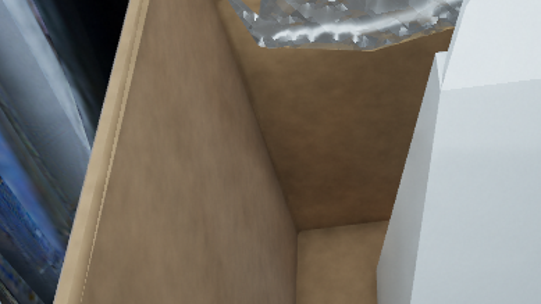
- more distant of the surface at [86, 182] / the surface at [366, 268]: the surface at [366, 268]
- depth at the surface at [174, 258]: 32.2 centimetres
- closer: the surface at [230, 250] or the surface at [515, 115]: the surface at [515, 115]
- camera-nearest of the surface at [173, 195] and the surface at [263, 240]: the surface at [173, 195]
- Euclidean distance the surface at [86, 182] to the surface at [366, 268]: 35.0 centimetres
